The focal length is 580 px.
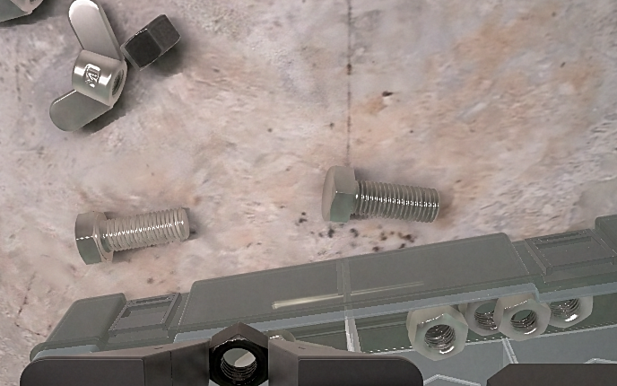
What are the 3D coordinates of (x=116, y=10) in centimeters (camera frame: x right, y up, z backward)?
(-7.8, 7.3, -23.6)

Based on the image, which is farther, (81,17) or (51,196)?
(51,196)

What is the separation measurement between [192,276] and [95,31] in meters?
0.124

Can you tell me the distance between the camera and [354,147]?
0.260 metres

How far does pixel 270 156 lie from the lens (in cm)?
26.2

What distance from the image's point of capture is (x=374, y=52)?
0.795 feet

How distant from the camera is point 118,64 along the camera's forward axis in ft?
0.760

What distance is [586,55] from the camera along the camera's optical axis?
9.54 inches

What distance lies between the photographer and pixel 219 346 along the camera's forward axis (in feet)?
0.623

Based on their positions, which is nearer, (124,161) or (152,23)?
(152,23)

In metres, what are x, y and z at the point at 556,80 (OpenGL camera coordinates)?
(0.100, 0.045, -0.247)

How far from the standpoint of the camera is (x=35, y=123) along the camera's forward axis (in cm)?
25.6

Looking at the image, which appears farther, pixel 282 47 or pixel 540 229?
pixel 540 229

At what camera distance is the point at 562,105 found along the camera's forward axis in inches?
9.88

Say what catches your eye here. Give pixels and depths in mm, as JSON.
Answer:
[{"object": "black nut", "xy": [256, 346], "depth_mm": 190}, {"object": "silver fastener", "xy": [86, 99], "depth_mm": 239}]

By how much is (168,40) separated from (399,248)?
141 mm

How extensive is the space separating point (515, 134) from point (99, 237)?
0.620ft

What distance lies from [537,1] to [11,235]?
25.8 centimetres
